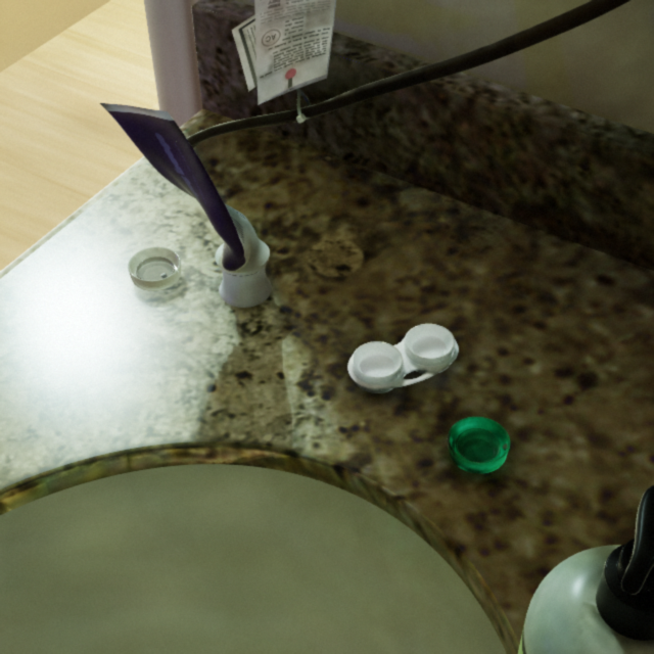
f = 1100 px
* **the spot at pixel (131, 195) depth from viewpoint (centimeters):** 72.3
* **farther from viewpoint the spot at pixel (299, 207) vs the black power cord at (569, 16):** spot at pixel (299, 207)
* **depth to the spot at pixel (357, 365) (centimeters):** 59.7
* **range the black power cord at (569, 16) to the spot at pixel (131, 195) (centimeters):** 32.7
